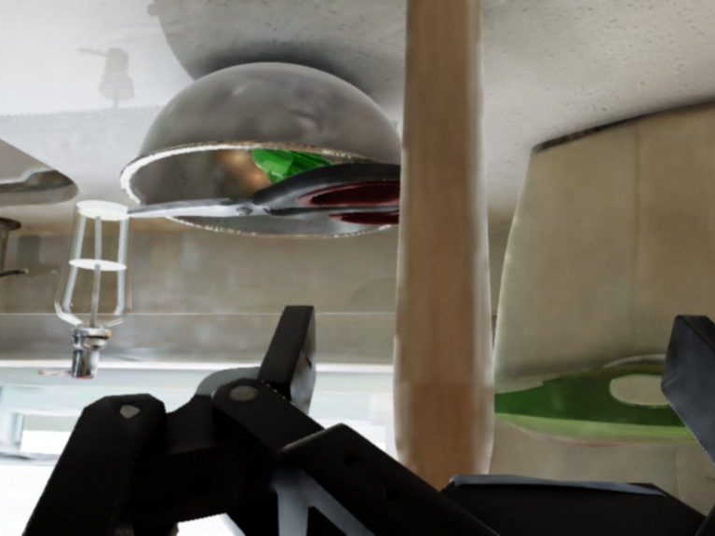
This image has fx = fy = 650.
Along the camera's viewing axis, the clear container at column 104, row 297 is 68cm out.
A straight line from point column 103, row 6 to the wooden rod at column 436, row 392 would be 28cm long.
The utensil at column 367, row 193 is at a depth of 39cm.
